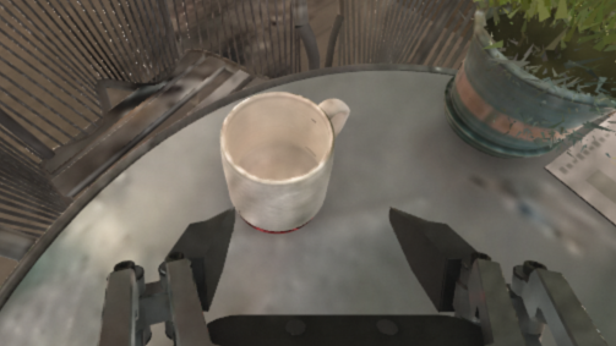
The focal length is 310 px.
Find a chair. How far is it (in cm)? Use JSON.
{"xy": [162, 95], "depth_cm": 73.2}
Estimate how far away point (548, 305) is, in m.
0.069
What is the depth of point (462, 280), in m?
0.093
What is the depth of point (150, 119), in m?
0.697
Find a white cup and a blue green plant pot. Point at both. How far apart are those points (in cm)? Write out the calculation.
White cup: pixel (262, 143), depth ≈ 31.4 cm
Blue green plant pot: pixel (552, 75), depth ≈ 27.8 cm
Gap across the image ≈ 27.0 cm
Depth gap = 31.4 - 27.8 = 3.6 cm
Straight-line distance = √(gap across the image² + depth gap²) = √(27.0² + 3.6²) = 27.2 cm
